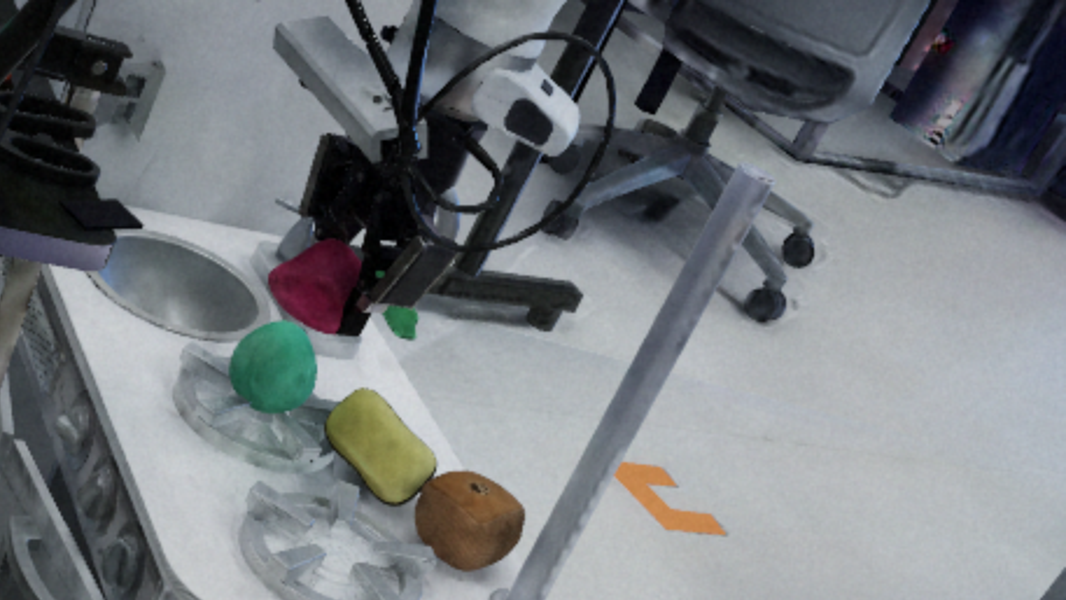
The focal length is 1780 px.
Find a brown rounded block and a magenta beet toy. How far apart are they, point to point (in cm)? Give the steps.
Brown rounded block: pixel (493, 521), depth: about 124.7 cm
Magenta beet toy: pixel (323, 290), depth: about 119.5 cm
Difference across the image: about 19.8 cm
Depth difference = 124.7 - 119.5 = 5.2 cm
Straight-line distance = sqrt(difference across the image^2 + depth difference^2) = sqrt(19.8^2 + 5.2^2) = 20.5 cm
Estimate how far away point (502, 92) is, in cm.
110.8
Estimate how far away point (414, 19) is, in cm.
111.5
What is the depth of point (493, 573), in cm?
129.3
